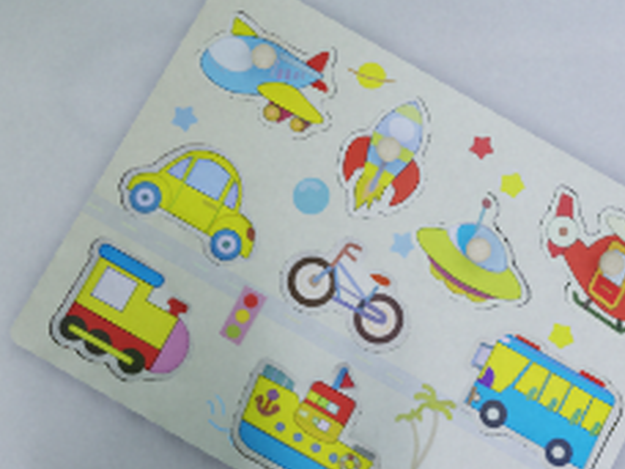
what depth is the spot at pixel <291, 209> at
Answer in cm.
36.2 cm.
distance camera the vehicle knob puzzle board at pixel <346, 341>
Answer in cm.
35.5 cm.
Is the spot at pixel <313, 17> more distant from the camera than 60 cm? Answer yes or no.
No.
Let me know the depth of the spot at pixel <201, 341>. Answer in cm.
36.3 cm.
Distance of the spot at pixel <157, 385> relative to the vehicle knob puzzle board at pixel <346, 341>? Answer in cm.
9.6 cm.
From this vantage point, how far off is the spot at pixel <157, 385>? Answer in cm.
36.4 cm.
